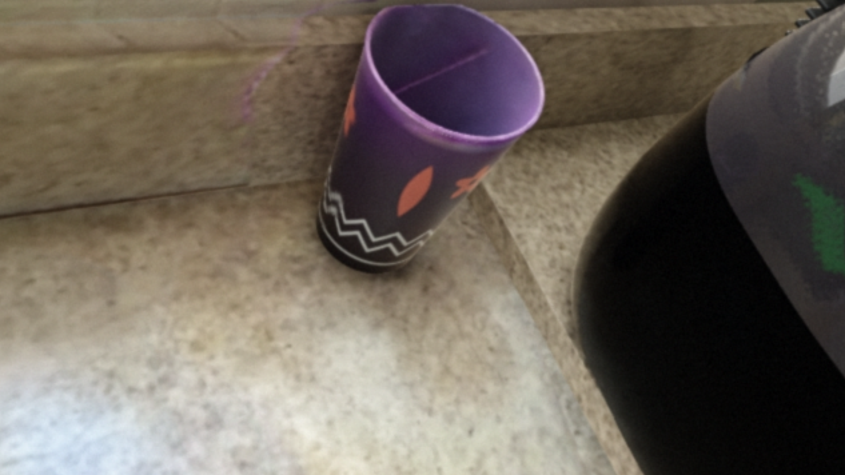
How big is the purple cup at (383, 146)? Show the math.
Actual size ≈ 14.7 cm
Opposite edges: (315, 222), (497, 23)
Apparent size = sqrt((497 - 315)^2 + (222 - 23)^2) = 270 px
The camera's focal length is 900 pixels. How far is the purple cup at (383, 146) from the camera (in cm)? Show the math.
Depth = focal length * actual size / apparent size = 900 * 14.7 / 270 = 49.0 cm
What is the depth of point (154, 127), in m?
0.428
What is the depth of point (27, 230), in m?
0.436
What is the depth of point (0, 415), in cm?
37.9
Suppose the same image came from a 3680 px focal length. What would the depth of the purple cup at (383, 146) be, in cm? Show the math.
Depth = focal length * actual size / apparent size = 3680 * 14.7 / 270 = 200.4 cm
